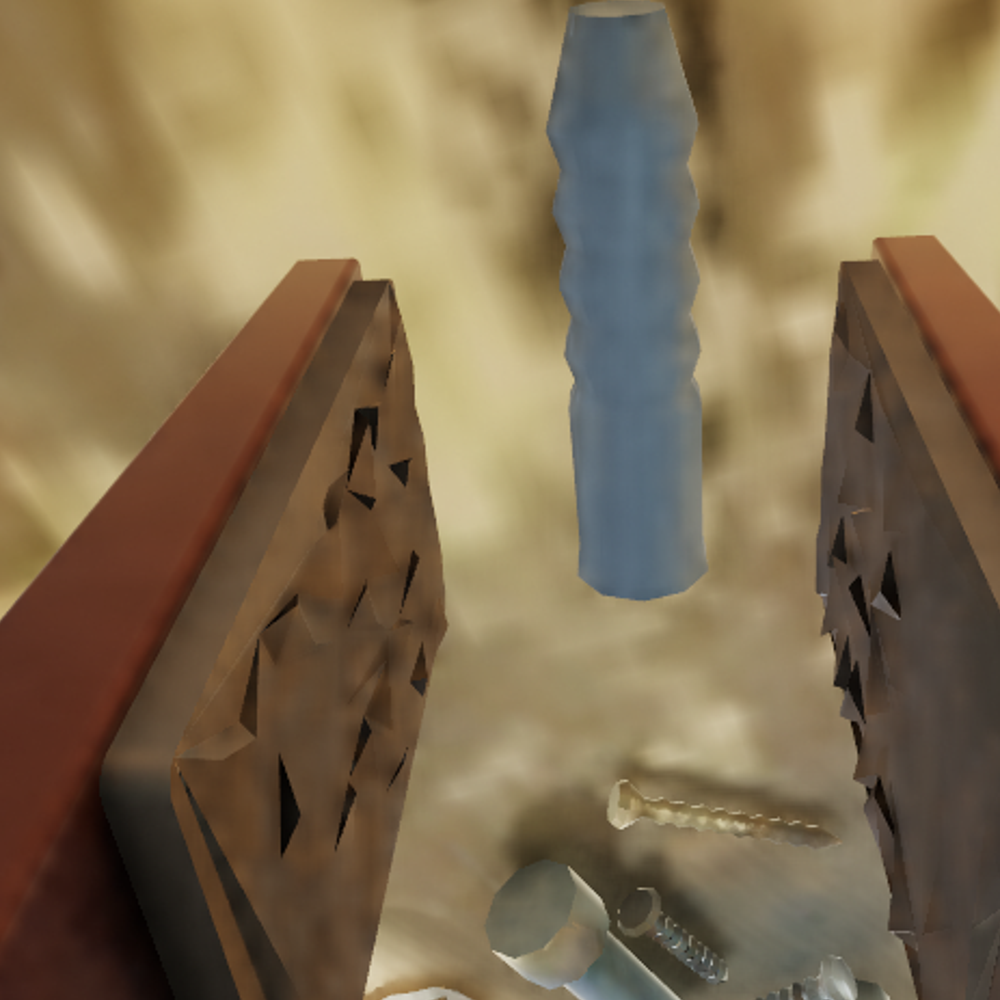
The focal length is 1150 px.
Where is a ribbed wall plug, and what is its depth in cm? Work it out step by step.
Position in the image: (605, 180)
Edge pixels: (618, 0), (633, 599)
Apparent size = sqrt((633 - 618)^2 + (599 - 0)^2) = 599 px
True size ≈ 4.0 cm
Depth = focal length * true size / apparent size = 1150 * 4.0 / 599 = 7.7 cm
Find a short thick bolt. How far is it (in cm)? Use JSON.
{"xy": [582, 955], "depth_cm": 11.4}
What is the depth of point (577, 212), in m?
0.07
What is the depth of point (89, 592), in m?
0.04
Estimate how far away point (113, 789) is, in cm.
3.2
